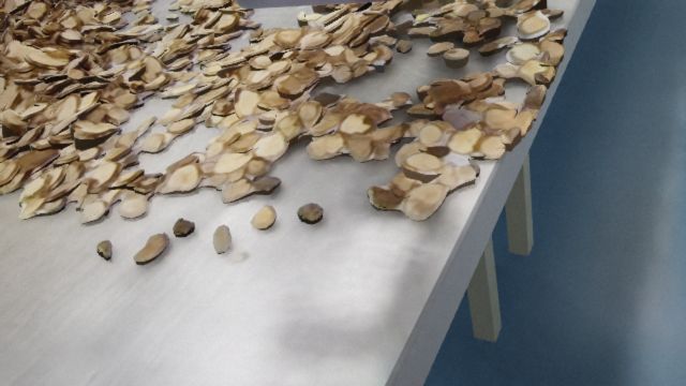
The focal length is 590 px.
* **the point at (x=571, y=214) camera depth:** 1250 millimeters.
* **d_depth(the point at (x=95, y=216), the point at (x=397, y=291)):** 72 millimeters.
* **foreground pick, the point at (x=409, y=163) vs the point at (x=677, y=160):** The point at (x=409, y=163).
* **the point at (x=129, y=60) z-depth:** 407 millimeters.
